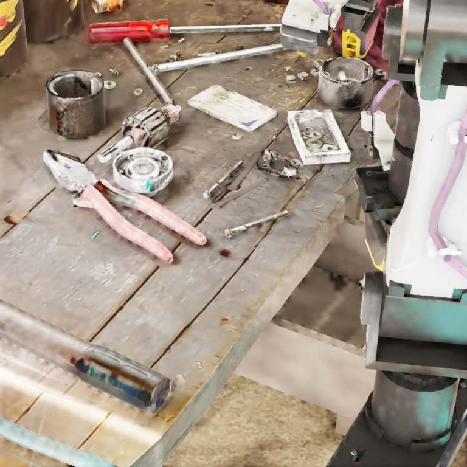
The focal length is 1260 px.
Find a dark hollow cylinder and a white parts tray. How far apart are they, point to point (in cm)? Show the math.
Dark hollow cylinder: pixel (76, 98), depth ≈ 127.0 cm
White parts tray: pixel (331, 132), depth ≈ 131.0 cm
Difference across the image ≈ 26.1 cm
Depth difference = 131.0 - 127.0 = 4.0 cm
Distance = √(difference across the image² + depth difference²) = √(26.1² + 4.0²) = 26.4 cm
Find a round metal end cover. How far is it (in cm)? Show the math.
Position in the image: (155, 173)
Edges: (113, 172), (173, 172)
Apparent size = 173 - 113 = 60 px
True size ≈ 5.7 cm
Distance = focal length · true size / apparent size = 1260 · 5.7 / 60 = 119.7 cm
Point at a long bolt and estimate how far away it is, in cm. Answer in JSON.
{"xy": [227, 234], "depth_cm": 116.7}
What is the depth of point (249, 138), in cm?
130.7
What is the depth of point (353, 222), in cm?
127.4
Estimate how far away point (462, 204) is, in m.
0.818
